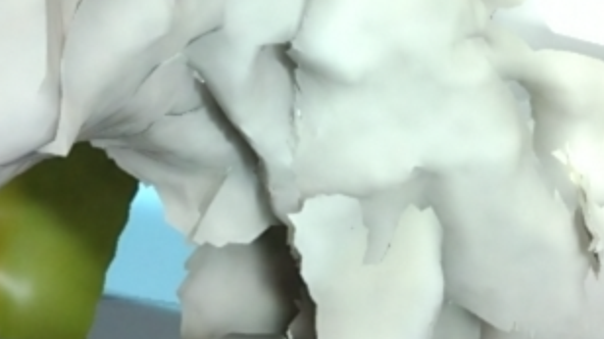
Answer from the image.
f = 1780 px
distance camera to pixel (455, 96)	7.3 centimeters
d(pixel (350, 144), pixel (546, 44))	0.9 centimeters
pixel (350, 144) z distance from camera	7.4 centimeters
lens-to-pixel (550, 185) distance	7.7 centimeters
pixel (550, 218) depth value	7.7 centimeters
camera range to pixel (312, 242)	7.6 centimeters
